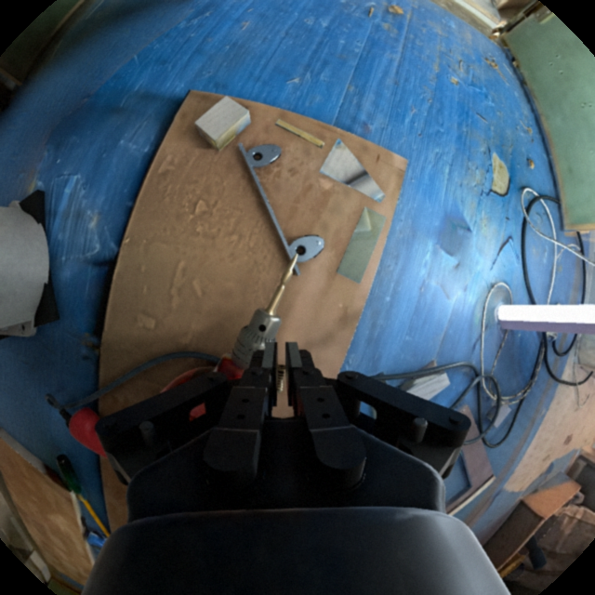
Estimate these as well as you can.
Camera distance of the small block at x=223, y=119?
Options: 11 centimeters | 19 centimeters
19 centimeters

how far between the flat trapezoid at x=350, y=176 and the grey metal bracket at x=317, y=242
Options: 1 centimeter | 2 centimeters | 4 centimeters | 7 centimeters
7 centimeters

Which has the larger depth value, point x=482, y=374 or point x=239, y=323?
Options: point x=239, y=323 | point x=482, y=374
point x=482, y=374

